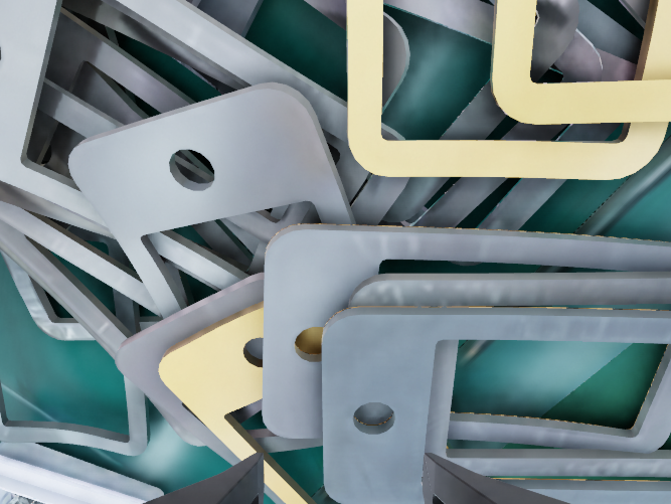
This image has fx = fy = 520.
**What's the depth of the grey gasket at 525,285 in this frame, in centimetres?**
18.3 cm.

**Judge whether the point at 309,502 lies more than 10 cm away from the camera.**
Yep.

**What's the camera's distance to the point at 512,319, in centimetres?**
18.2 cm.

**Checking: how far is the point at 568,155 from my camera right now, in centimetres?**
16.6 cm.

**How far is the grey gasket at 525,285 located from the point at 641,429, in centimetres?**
9.3 cm.

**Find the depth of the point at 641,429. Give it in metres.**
0.218 m.

